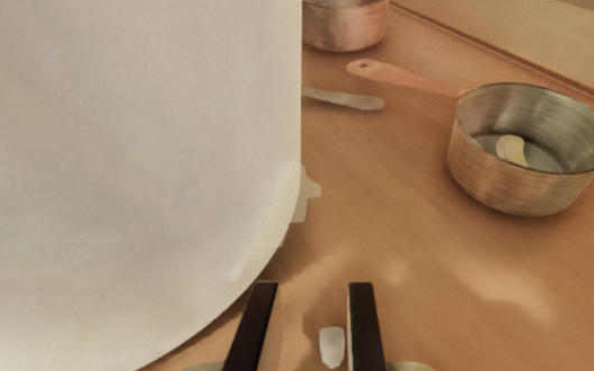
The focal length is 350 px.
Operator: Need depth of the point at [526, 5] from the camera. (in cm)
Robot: 20.5
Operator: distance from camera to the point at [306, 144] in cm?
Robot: 18.6
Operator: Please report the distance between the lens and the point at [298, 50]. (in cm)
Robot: 9.8
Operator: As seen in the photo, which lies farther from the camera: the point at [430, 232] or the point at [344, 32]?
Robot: point at [344, 32]
